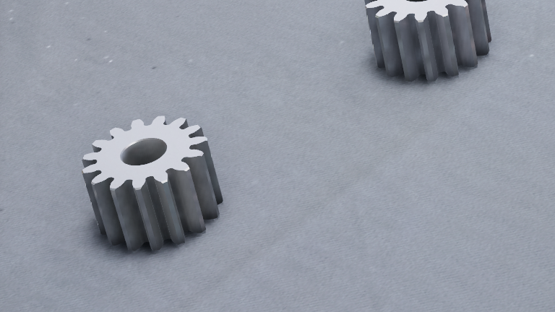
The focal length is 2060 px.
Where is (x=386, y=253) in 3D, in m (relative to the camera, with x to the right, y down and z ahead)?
(0.034, 0.031, 0.647)

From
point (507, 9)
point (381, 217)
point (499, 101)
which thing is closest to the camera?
point (381, 217)

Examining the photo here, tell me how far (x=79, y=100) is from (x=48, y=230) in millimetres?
81

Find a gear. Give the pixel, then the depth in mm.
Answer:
(131, 183), 665 mm

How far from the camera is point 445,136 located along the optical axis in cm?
69.5

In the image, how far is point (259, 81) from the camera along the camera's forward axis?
74.8cm

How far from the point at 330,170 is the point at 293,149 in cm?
2.1

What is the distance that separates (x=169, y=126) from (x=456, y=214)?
0.334ft

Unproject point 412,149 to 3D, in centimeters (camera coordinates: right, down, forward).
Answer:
(4.6, -0.2, 69.2)

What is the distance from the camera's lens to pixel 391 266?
0.641 metres

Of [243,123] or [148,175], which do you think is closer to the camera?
[148,175]

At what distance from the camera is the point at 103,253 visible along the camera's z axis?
2.224 feet

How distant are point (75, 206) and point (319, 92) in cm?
9.8

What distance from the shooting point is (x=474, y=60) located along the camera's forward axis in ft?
2.381

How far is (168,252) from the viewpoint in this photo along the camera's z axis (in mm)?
671

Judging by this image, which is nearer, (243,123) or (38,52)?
(243,123)

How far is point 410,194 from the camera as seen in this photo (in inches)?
26.40

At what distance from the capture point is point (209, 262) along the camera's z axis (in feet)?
2.171
